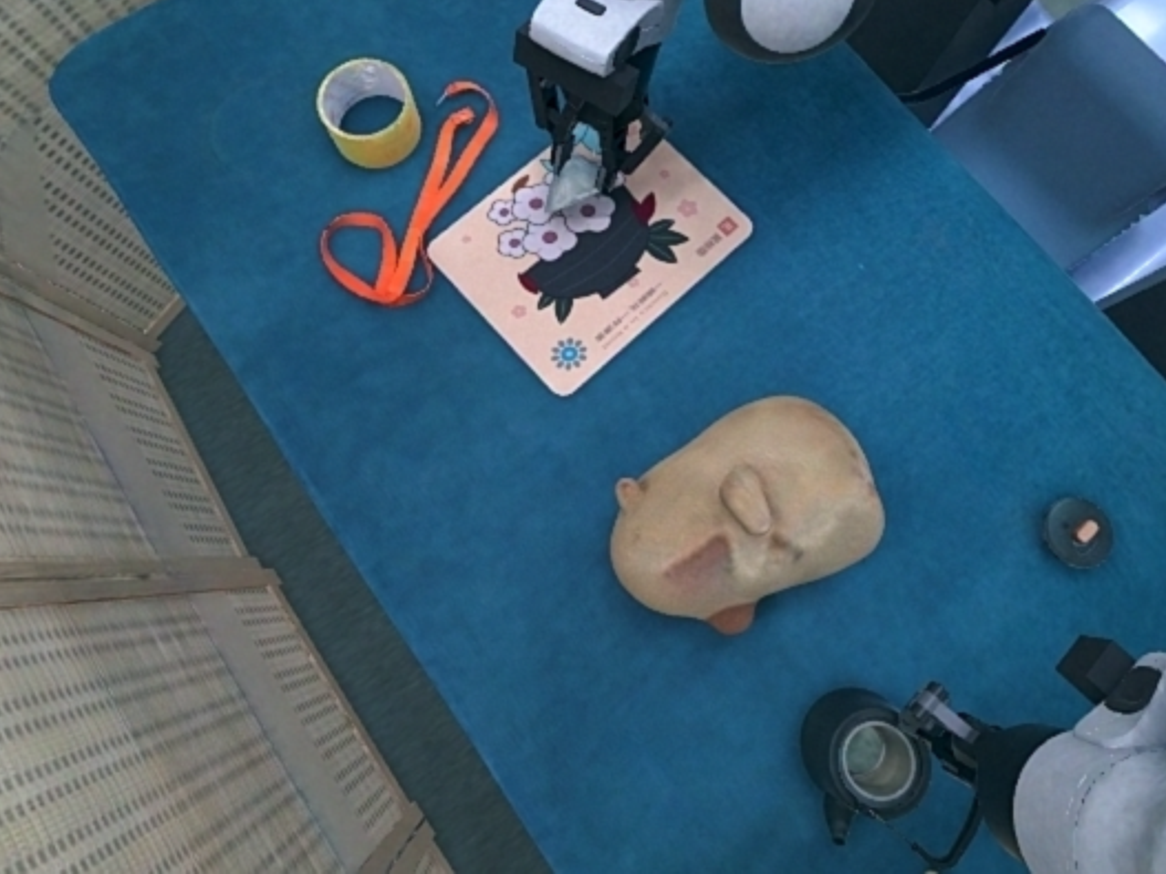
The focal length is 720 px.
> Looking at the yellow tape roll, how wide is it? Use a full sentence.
The breadth of the yellow tape roll is about 3.5 inches.
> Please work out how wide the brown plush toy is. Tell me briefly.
Edge to edge, the brown plush toy spans 5.2 inches.
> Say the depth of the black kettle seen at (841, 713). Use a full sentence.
The photo places the black kettle seen at (841, 713) at a depth of 22.5 inches.
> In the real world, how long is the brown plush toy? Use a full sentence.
The longest side of the brown plush toy is approximately 8.3 inches.
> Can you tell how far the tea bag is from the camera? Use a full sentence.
In camera coordinates, the tea bag has a depth of 26.5 inches.
